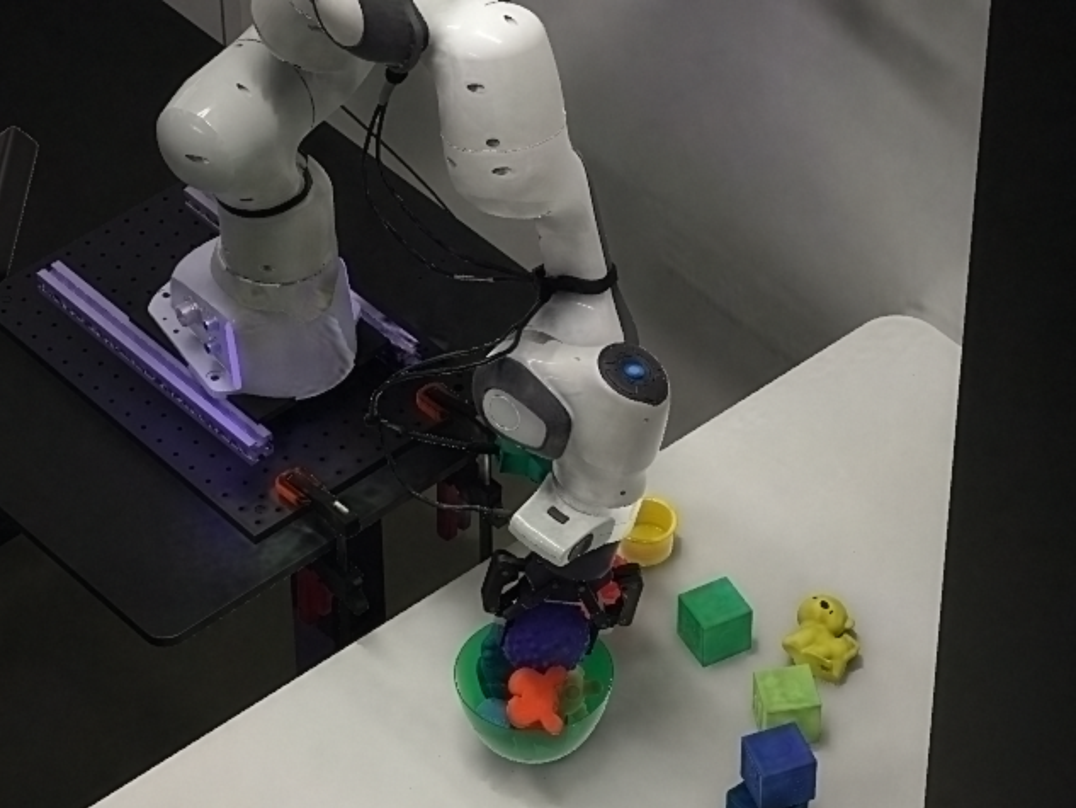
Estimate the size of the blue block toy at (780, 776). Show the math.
Actual span ≈ 7.3 cm
Endpoints: (767, 730), (789, 806)
Apparent span = sqrt((789 - 767)^2 + (806 - 730)^2) = 79 px
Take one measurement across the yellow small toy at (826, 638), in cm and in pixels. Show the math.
Actual span ≈ 6.8 cm
Endpoints: (797, 619), (854, 656)
Apparent span = sqrt((854 - 797)^2 + (656 - 619)^2) = 68 px
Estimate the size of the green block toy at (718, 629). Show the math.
Actual span ≈ 7.5 cm
Endpoints: (700, 585), (729, 657)
Apparent span = sqrt((729 - 700)^2 + (657 - 585)^2) = 78 px
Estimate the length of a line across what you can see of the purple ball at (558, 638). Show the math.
Actual span ≈ 7.8 cm
Endpoints: (506, 633), (589, 642)
Apparent span = sqrt((589 - 506)^2 + (642 - 633)^2) = 83 px
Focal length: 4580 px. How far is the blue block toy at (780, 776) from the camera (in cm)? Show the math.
Depth = focal length * actual span / apparent span = 4580 * 7.3 / 79 = 423.2 cm
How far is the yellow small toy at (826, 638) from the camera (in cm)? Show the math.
Depth = focal length * actual span / apparent span = 4580 * 6.8 / 68 = 458.0 cm
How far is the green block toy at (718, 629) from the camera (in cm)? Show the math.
Depth = focal length * actual span / apparent span = 4580 * 7.5 / 78 = 440.4 cm
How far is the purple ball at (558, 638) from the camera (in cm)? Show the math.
Depth = focal length * actual span / apparent span = 4580 * 7.8 / 83 = 430.4 cm
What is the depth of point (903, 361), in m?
4.705
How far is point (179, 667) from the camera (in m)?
5.260
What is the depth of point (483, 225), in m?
5.398
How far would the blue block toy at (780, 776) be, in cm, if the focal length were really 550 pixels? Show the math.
Depth = focal length * actual span / apparent span = 550 * 7.3 / 79 = 50.8 cm
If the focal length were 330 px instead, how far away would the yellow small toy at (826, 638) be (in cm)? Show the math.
Depth = focal length * actual span / apparent span = 330 * 6.8 / 68 = 33.0 cm
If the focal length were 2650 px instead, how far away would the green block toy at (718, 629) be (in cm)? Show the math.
Depth = focal length * actual span / apparent span = 2650 * 7.5 / 78 = 254.8 cm
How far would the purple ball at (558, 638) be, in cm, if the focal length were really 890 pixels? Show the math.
Depth = focal length * actual span / apparent span = 890 * 7.8 / 83 = 83.6 cm
